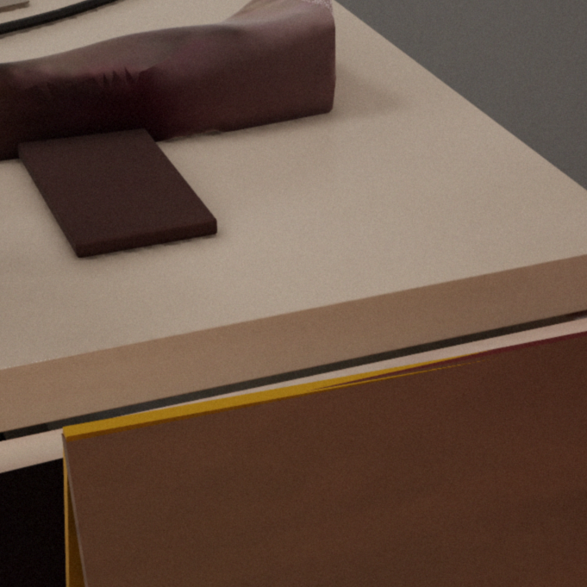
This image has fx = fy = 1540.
The bag at column 270, row 45 vs the surface at column 417, row 279: is the first one farther from the camera?
yep
More than 45 cm between the camera and the surface at column 461, row 377?
nope
From the camera's viewpoint, is the surface at column 434, row 487 closer in than the thin rectangular panel at column 107, row 197?
yep
depth from camera for the surface at column 322, row 128
Tell me briefly.
The surface at column 322, row 128 sits about 49.5 cm away.
Depth comparison between the surface at column 103, row 263 and the surface at column 312, row 427: which is farther? Tell me briefly.
The surface at column 103, row 263 is farther.
Estimate the camera's range to the surface at column 421, row 487. Tell me briefly.
It's 27.5 cm away.
